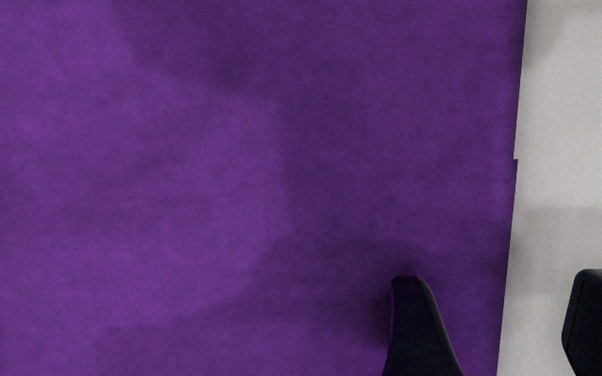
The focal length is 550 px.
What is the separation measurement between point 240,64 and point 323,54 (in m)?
0.016

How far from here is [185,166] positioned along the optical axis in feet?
0.359

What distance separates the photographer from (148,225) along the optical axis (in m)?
0.111

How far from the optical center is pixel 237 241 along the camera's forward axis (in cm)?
11.5

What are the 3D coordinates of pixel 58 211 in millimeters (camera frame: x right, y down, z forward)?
(-47, 4, 107)

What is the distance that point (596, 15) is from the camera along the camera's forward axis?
0.122 metres

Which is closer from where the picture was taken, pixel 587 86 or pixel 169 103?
pixel 169 103

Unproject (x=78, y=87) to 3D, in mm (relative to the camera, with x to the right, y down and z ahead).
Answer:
(-41, -19, 102)

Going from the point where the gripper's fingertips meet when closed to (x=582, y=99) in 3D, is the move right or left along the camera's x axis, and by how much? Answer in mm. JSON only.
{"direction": "right", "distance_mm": 24}

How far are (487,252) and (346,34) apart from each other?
2.33 inches

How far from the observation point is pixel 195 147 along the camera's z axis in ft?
0.357

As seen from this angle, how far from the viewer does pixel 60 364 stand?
11.5cm

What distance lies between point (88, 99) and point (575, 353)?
4.56 inches

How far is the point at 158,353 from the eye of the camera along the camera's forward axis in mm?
118

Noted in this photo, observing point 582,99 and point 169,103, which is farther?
point 582,99

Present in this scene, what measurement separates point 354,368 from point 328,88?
0.065 meters

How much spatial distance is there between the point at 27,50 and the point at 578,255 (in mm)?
131

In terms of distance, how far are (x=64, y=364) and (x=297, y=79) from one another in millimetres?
77

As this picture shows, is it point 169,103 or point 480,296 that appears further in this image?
point 480,296

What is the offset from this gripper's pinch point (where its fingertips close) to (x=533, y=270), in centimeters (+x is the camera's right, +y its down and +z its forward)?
(1.6, -0.6, 1.1)

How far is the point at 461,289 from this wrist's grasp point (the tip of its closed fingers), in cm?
0.5

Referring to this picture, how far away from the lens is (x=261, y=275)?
0.118m

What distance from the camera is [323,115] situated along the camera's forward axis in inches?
4.39

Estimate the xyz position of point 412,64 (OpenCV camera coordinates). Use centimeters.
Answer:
(2.3, -2.5, 11.2)
